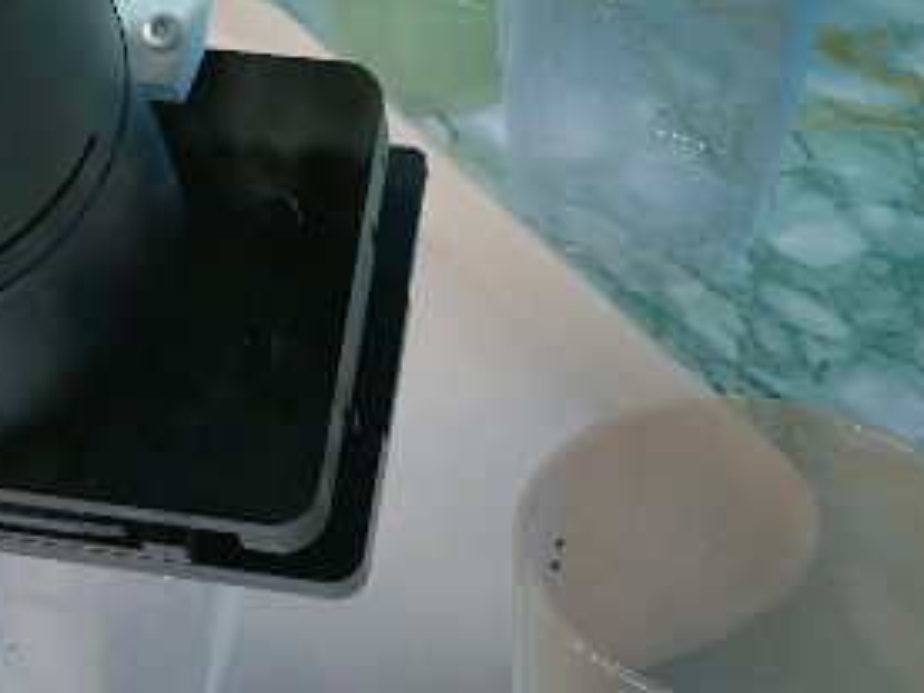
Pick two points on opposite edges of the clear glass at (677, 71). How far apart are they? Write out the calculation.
Actual size ≈ 6.5 cm
Edge pixels: (503, 71), (805, 71)
Size in pixels = 805 − 503 = 302 px
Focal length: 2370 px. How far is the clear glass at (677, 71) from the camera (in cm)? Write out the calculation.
Distance from the camera = focal length × actual size / size in pixels = 2370 × 6.5 / 302 = 51.0 cm
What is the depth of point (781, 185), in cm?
57.4
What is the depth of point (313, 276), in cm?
30.8
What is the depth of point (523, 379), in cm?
50.9
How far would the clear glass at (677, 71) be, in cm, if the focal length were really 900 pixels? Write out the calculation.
Distance from the camera = focal length × actual size / size in pixels = 900 × 6.5 / 302 = 19.4 cm
